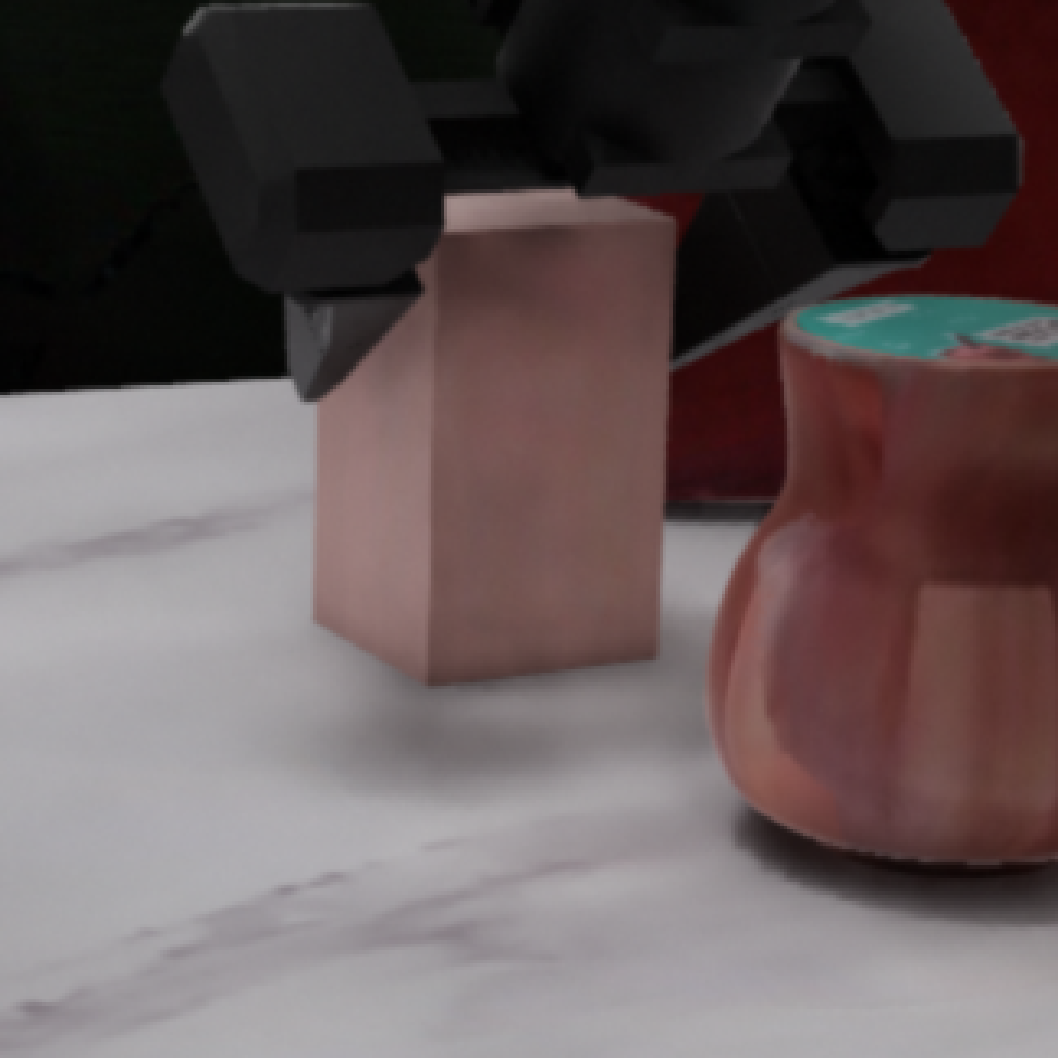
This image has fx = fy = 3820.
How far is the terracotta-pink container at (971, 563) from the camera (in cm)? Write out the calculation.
Real size ~ 11.4 cm
Edges: (950, 297), (950, 878)
Size in pixels = 878 - 297 = 581 px
Distance from the camera = focal length * real size / size in pixels = 3820 * 11.4 / 581 = 75.0 cm
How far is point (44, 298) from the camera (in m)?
1.66
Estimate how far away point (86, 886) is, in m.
0.71
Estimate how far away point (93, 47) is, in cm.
169.3
